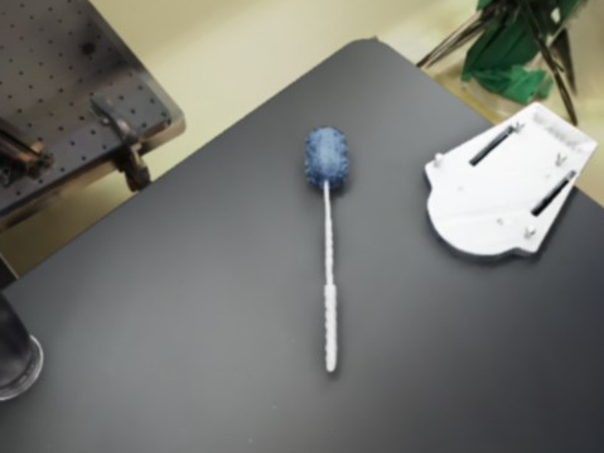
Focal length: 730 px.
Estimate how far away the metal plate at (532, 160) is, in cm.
99.7
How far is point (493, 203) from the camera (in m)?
0.996
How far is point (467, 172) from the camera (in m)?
1.020
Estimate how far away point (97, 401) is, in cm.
84.7
